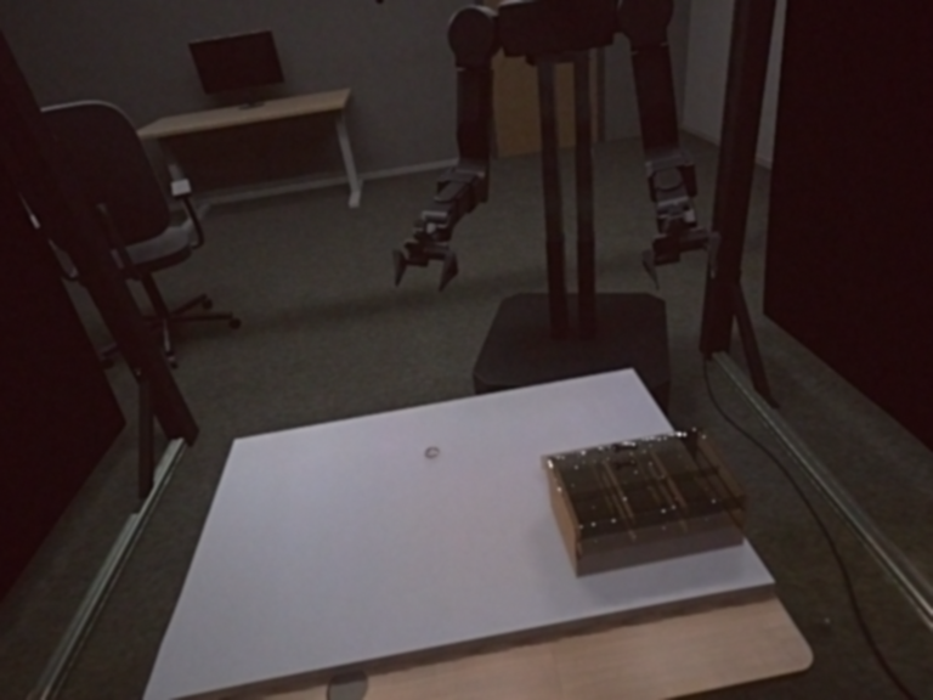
- the brown drawer box near x=689, y=472 length estimate (inches): 10
- width of the brown drawer box near x=689, y=472 in scene (inches): 7
- the brown drawer box near x=689, y=472 range from camera (inches): 30
- the white tabletop near x=350, y=536 depth (inches): 35
